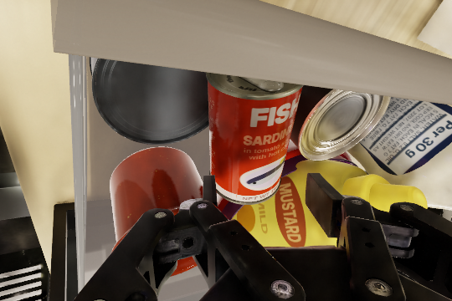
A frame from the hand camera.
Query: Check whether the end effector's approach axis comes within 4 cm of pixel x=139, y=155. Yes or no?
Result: no
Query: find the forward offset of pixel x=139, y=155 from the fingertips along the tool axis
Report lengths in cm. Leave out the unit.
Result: 5.4
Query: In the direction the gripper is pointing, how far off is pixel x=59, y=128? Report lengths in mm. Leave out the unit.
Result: 42
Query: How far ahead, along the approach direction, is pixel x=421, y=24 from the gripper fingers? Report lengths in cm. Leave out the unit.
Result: 12.6
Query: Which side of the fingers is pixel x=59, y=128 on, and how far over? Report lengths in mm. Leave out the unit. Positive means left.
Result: 145
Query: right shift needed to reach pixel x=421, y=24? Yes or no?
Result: yes
